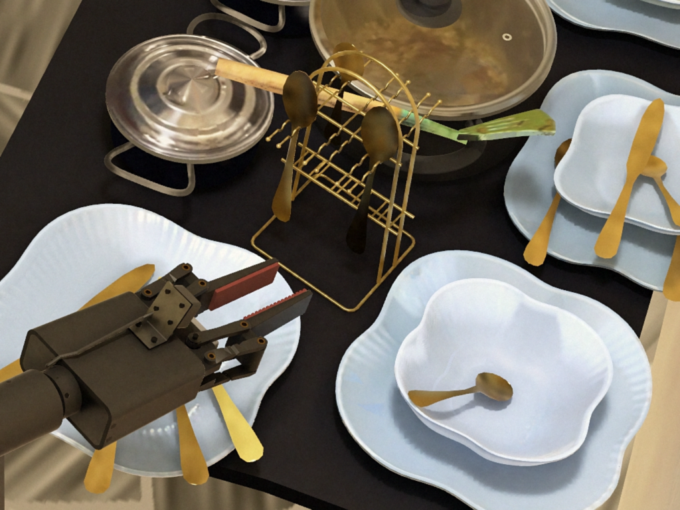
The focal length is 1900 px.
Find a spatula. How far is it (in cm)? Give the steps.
Position in the image: (490, 131)
Endpoints: (430, 132), (555, 122)
Size in pixels = √((555 - 430)² + (132 - 122)²) = 125 px
True size ≈ 11.0 cm
Distance from the camera = focal length × true size / size in pixels = 1900 × 11.0 / 125 = 167.2 cm
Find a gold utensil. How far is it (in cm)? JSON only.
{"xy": [531, 252], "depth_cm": 170.7}
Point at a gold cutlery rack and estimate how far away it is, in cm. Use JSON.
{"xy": [389, 210], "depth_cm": 161.3}
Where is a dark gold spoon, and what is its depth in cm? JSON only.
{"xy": [379, 120], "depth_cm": 154.0}
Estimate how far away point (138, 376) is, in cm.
135.2
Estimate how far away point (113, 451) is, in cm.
151.8
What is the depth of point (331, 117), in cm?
166.4
